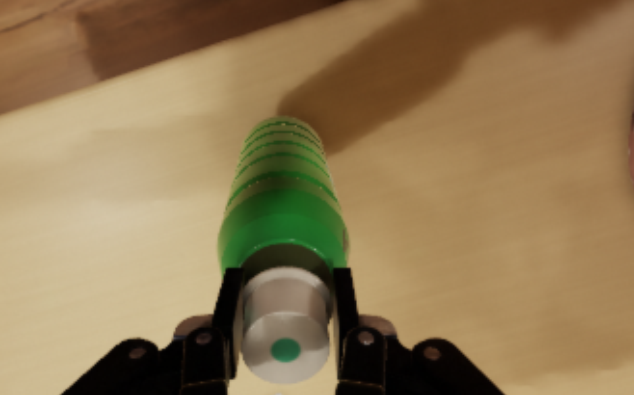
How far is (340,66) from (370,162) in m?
0.08

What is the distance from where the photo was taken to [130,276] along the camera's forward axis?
42.4 cm

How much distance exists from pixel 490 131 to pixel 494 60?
0.187 ft

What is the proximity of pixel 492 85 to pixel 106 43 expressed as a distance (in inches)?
25.69

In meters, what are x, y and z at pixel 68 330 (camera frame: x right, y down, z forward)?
(-0.236, 0.125, 0.442)

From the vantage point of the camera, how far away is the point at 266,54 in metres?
0.36

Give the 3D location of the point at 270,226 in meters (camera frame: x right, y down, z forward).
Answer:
(-0.019, 0.011, 0.188)

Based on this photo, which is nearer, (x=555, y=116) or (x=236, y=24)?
(x=555, y=116)

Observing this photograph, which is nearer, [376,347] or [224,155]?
[376,347]

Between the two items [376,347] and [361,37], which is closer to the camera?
[376,347]

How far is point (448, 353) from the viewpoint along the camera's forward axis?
13.7 centimetres

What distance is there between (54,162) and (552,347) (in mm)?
485

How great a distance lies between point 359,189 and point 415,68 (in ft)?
0.36

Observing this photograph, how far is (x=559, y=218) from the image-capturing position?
1.369 feet

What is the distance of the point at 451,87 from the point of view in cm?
37.2

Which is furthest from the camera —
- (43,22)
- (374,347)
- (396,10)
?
(43,22)

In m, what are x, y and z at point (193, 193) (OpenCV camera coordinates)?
(-0.106, -0.004, 0.397)

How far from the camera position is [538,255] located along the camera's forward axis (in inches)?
16.92

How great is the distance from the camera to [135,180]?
39.1 centimetres

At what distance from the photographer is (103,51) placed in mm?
769

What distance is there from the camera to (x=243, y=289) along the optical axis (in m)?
0.17

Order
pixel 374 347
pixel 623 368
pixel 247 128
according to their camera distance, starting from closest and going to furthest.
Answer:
pixel 374 347 → pixel 247 128 → pixel 623 368

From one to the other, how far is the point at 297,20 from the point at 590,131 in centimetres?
25.5
